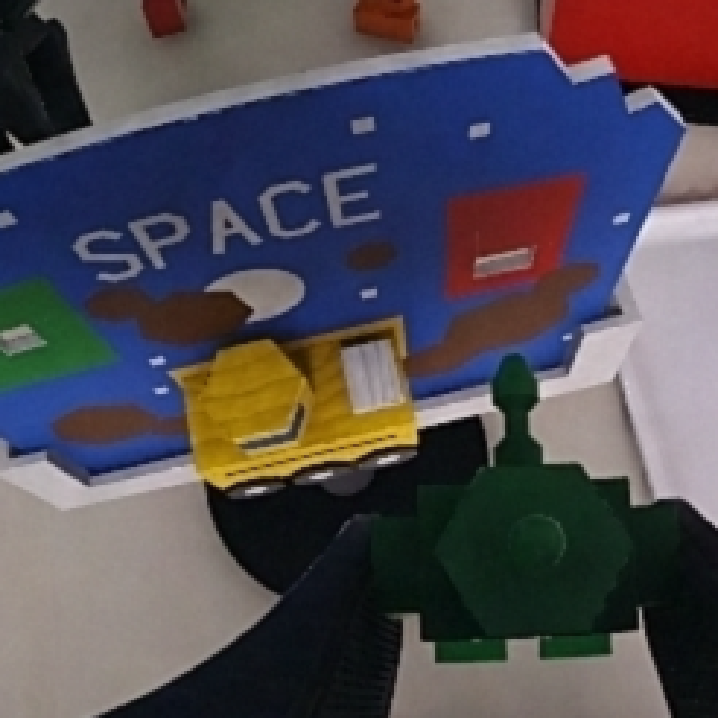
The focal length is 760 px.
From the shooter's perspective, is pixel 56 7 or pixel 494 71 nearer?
pixel 494 71

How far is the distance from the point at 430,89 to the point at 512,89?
0.051 feet

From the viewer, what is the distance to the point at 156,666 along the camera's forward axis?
12.98 inches

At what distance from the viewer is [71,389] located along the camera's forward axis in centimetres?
20.8

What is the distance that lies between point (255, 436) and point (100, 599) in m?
0.212

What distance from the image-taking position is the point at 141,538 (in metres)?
0.355

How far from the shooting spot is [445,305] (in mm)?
209

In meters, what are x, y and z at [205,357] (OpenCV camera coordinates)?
(-0.042, 0.000, 0.208)

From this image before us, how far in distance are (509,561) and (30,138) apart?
9.17 inches

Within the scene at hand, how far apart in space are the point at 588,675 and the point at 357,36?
40.5cm

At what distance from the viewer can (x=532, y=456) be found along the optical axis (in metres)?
0.117

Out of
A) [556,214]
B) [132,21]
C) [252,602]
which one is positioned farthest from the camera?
[132,21]

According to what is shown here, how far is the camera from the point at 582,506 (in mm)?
83

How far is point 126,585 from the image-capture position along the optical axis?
34.7cm

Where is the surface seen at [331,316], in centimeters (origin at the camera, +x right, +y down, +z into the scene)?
(-0.7, -1.1, 20.2)

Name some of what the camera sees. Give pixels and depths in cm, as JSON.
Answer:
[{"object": "moon buggy", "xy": [319, 404], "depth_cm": 20.7}, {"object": "upright panel", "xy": [62, 252], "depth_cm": 14.8}]

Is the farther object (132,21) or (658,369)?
(132,21)

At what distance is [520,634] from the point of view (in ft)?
0.258
